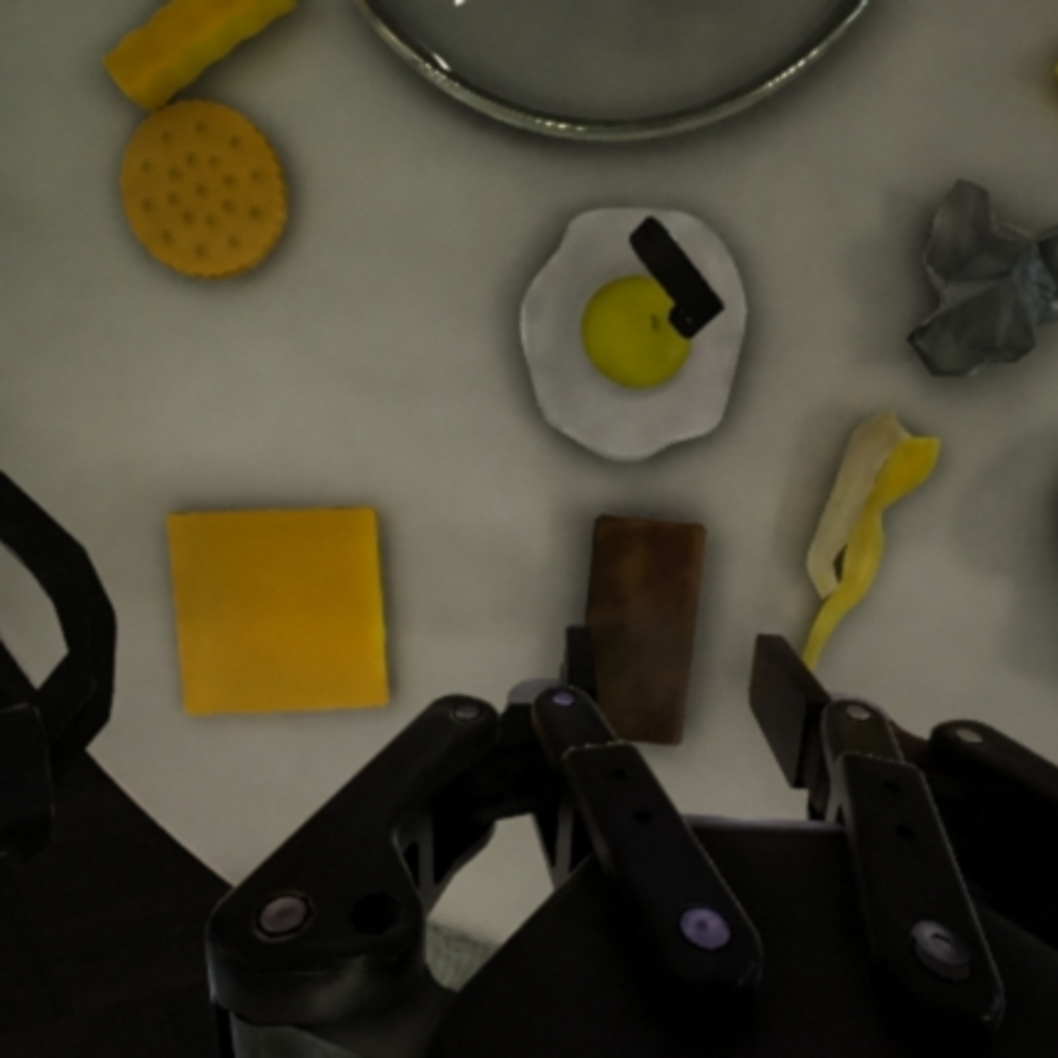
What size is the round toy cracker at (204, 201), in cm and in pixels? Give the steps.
True span ~ 4.7 cm
Edge pixels: (204, 102), (204, 278)
Span in pixels = 278 - 102 = 176 px
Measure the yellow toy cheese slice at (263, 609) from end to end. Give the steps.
True span ~ 6.5 cm
Edge pixels: (176, 614), (383, 604)
Span in pixels = sqrt((383 - 176)**2 + (614 - 604)**2) = 207 px
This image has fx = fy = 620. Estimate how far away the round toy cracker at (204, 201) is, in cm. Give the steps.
Distance = focal length * true span / span in pixels = 620 * 4.7 / 176 = 16.6 cm
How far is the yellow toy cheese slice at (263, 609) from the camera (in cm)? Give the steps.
Distance = focal length * true span / span in pixels = 620 * 6.5 / 207 = 19.5 cm
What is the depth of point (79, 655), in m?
0.07
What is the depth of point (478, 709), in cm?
11.6
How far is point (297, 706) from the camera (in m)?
0.19
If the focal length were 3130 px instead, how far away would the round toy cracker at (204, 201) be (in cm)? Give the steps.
Distance = focal length * true span / span in pixels = 3130 * 4.7 / 176 = 83.6 cm
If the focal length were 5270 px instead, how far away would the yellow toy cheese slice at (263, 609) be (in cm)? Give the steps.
Distance = focal length * true span / span in pixels = 5270 * 6.5 / 207 = 165.5 cm
